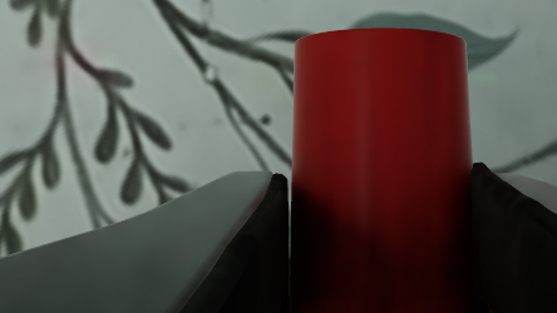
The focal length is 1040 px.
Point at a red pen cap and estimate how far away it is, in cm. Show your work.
Position in the image: (359, 258)
Opposite edges: (292, 170), (470, 170)
Size in pixels = 470 - 292 = 178 px
Physical size ≈ 1.5 cm
Distance = focal length × physical size / size in pixels = 1040 × 1.5 / 178 = 8.8 cm
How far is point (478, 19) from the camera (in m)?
0.186
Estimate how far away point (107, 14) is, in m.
0.163
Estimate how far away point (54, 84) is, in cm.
15.9
